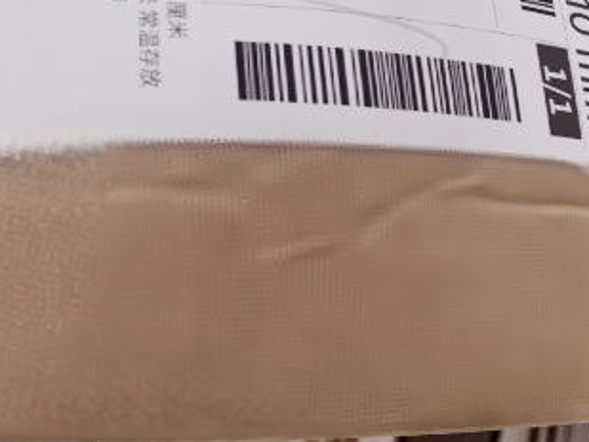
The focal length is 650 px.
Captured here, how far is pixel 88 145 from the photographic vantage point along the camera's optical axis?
7.8 cm

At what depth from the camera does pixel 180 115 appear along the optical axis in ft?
0.27

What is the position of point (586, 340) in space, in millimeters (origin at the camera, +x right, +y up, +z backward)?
(45, -17, -92)

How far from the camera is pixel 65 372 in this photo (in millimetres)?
72

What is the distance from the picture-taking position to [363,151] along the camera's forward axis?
0.287 ft

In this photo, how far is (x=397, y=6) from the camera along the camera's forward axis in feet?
0.30

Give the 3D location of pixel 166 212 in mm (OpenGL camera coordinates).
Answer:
(-16, 1, -79)

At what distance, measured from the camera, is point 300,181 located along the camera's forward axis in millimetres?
84

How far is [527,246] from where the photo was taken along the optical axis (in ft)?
0.30

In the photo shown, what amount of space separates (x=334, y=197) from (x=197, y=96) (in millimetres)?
22

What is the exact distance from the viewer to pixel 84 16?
0.08 meters

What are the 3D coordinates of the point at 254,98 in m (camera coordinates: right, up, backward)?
(-0.005, 0.016, -0.085)

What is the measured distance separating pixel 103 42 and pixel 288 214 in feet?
0.11

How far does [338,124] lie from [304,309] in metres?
0.03

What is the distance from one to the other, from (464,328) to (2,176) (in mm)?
63

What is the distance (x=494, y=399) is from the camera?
8.7 centimetres
